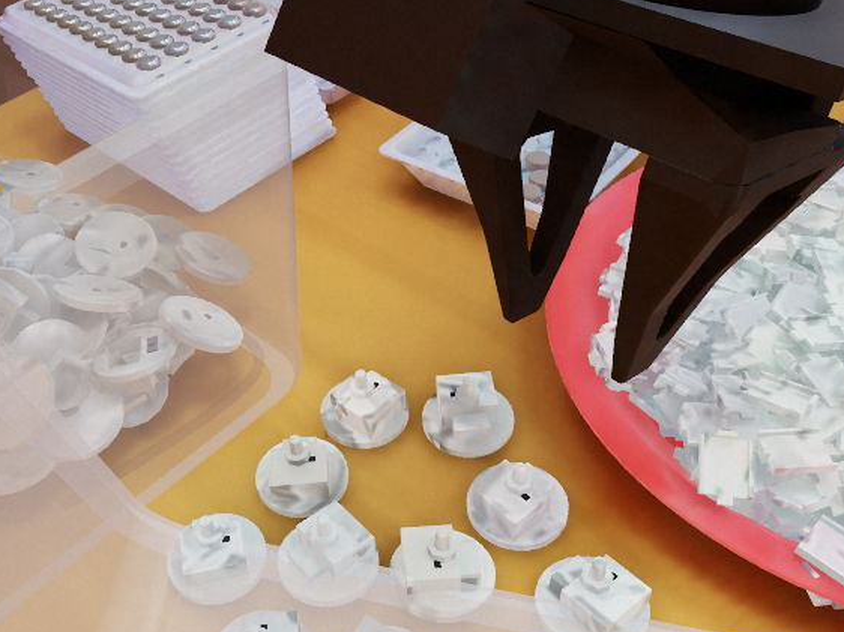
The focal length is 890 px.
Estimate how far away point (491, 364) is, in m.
0.339
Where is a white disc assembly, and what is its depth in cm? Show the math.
Position in the image: (524, 502)
Edges: (471, 483), (563, 529)
Apparent size = √((563 - 471)² + (529 - 483)²) = 103 px
Actual size ≈ 3.2 cm
Depth = focal length · actual size / apparent size = 890 · 3.2 / 103 = 27.7 cm
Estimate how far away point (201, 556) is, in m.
0.275
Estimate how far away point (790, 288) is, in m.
0.299
